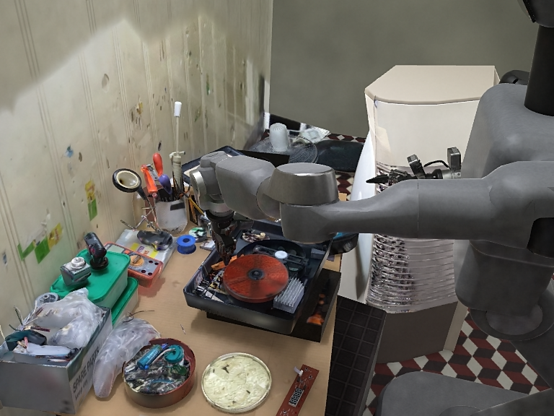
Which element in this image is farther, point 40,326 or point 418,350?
point 418,350

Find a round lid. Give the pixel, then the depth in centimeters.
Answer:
(246,390), 108.3 centimeters

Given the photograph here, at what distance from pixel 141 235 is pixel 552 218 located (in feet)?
3.590

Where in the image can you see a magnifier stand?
(126, 183)

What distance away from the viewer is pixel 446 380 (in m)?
1.551

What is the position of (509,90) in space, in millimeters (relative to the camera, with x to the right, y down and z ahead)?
(419, -211, 908)

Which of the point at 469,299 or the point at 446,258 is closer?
the point at 469,299

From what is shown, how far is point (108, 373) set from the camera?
104.4cm

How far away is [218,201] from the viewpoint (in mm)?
1106

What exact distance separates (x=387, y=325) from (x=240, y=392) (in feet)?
2.943

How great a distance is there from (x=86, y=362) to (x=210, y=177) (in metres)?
0.456

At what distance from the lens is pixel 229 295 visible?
1228 mm

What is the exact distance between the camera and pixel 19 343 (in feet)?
3.087

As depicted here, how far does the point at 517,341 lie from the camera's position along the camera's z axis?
100.5 cm

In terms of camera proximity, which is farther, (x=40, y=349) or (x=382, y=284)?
(x=382, y=284)

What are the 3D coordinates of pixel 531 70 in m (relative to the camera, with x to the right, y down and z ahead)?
(0.410, -0.221, 0.811)

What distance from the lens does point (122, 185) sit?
132.2 cm

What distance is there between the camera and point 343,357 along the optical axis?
4.898 ft

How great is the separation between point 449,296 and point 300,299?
0.848 meters
